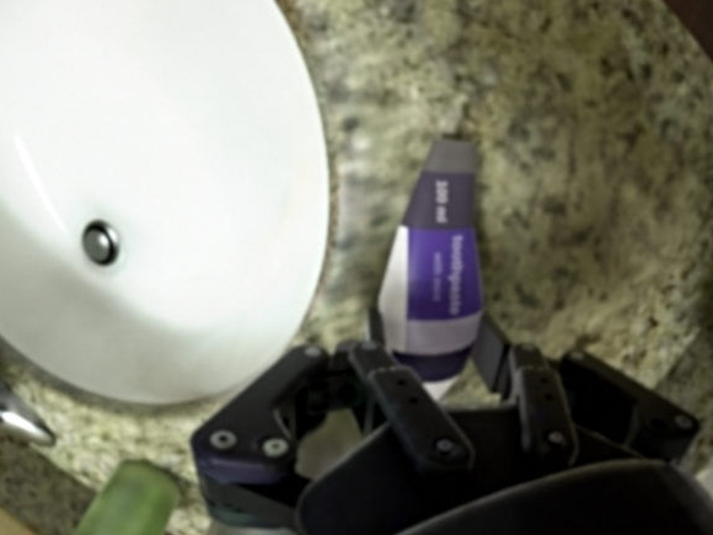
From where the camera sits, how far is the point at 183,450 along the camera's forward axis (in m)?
0.24

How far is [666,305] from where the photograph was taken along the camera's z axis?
0.604 ft

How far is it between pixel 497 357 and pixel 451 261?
0.134 ft

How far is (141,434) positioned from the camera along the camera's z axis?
23.4cm

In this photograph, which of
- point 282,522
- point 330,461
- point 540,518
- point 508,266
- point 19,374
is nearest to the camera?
point 540,518

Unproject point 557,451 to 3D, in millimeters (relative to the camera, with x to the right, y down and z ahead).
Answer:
(41, 38, 66)

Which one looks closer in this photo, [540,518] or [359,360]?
[540,518]

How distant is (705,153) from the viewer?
0.493ft

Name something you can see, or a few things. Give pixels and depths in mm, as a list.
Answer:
- green soap bottle (128, 501): 207 mm

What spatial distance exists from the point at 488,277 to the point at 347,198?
78 mm

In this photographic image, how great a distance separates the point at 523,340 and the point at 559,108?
11.9 centimetres

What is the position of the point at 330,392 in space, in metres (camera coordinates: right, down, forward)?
(-0.008, 0.040, 0.118)

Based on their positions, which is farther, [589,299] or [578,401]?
[589,299]

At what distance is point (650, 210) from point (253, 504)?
0.717ft

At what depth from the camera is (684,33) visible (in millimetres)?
128

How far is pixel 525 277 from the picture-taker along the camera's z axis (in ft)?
0.59

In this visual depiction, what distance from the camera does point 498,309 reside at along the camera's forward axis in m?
0.19

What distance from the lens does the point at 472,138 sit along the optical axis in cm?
15.8
